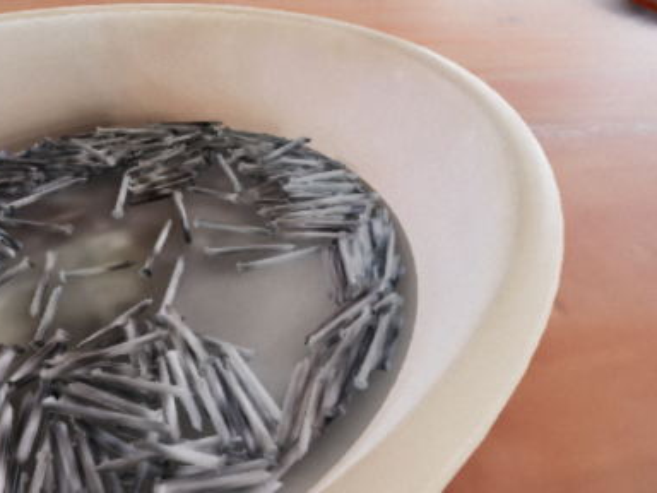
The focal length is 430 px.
1. Would you say the point at (x=9, y=485) lies more than 40 millimeters from where the camera is?
A) No
B) Yes
B
2. Would you say the small steel nail located at (x=47, y=322) lies more than 40 millimeters from where the camera is?
A) No
B) Yes
B
3. Would you say the point at (x=497, y=110) lies more than 210 millimeters from where the camera is?
A) Yes
B) No
B
4. Would you say the point at (x=553, y=206) lies more than 85 millimeters from where the camera is?
A) Yes
B) No
B
5. Would you say the point at (x=147, y=278) lies more than 50 millimeters from where the camera is?
A) No
B) Yes
B
